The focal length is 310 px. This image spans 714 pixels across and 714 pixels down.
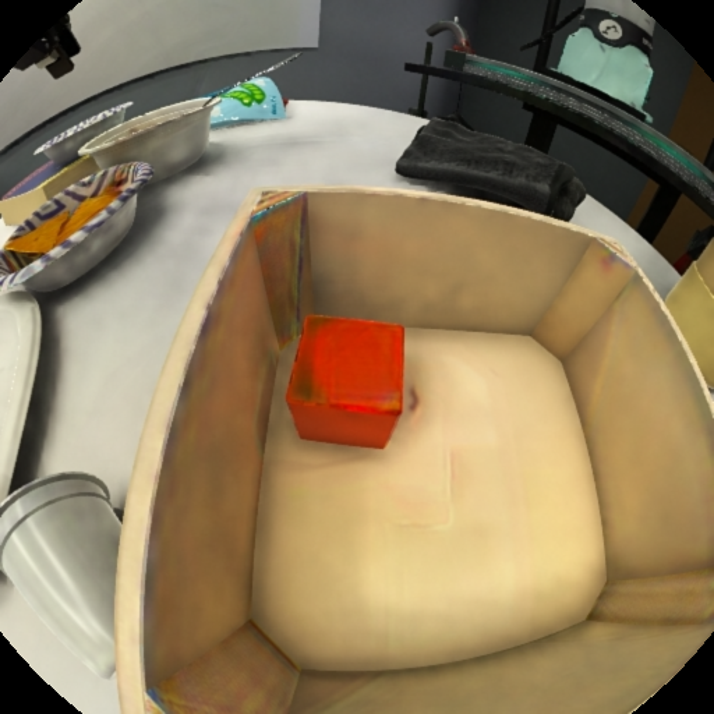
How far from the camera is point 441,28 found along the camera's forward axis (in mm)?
300

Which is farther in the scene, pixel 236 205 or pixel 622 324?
pixel 236 205

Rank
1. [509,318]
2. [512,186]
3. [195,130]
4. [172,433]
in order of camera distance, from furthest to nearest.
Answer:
[195,130]
[512,186]
[509,318]
[172,433]

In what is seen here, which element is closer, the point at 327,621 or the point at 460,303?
the point at 327,621

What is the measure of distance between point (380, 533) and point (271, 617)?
41 mm

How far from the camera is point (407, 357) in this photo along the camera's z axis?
0.380 ft

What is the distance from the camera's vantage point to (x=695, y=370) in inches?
1.95

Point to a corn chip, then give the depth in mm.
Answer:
(35,241), 128 mm

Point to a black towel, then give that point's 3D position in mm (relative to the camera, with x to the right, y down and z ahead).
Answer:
[442,151], at (67, -160, 198)

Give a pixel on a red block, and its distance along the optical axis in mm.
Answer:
[327, 403], 72 mm

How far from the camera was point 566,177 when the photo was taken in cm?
16.0

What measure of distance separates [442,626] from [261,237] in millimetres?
121

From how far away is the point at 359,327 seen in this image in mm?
86

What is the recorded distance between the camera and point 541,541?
7.7 centimetres

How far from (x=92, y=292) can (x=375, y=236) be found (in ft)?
0.564

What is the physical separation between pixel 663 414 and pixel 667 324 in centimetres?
2.8

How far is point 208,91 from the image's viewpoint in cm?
102.4

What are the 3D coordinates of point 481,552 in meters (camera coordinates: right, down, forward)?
(0.038, 0.060, 0.077)

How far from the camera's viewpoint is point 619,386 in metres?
0.082

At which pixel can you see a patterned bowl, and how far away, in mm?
[101,234], 135 mm

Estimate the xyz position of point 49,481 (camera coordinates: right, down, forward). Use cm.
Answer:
(-7.7, 3.1, 4.5)
